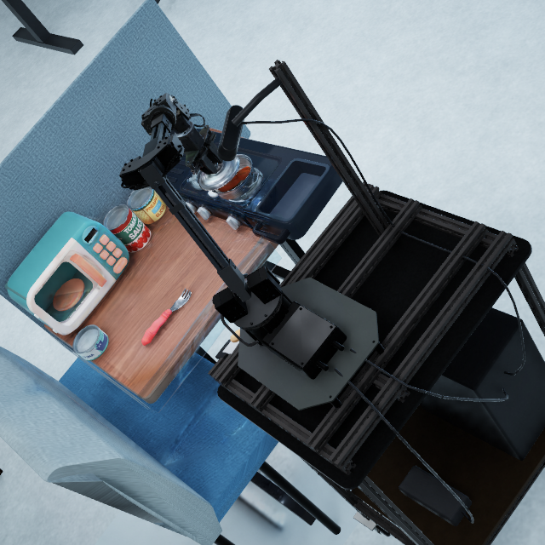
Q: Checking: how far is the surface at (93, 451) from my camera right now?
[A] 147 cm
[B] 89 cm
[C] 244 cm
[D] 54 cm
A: A
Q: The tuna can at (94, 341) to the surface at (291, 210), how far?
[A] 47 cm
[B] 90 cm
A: A
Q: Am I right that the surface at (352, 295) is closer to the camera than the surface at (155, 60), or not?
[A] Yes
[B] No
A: A
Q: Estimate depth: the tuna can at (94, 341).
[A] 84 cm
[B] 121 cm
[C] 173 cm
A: C
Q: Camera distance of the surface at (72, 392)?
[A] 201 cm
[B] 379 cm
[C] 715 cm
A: A
